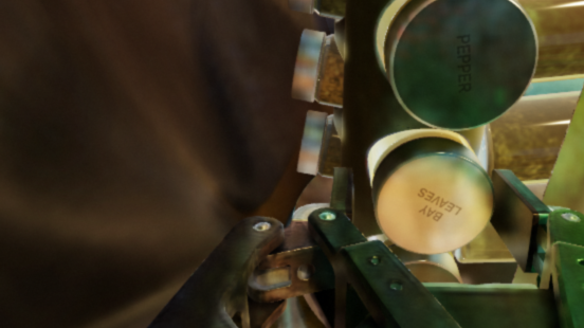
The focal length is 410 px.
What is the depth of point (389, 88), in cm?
15.9
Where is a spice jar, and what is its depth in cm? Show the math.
Pixel: (445, 76)
Edges: (387, 78), (534, 26)
Apparent span = sqrt((534 - 387)^2 + (78 - 26)^2) = 156 px
True span ≈ 4.3 cm
Depth = focal length * true span / apparent span = 410 * 4.3 / 156 = 11.3 cm
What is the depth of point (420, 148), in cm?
14.7
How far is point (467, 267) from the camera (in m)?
0.252
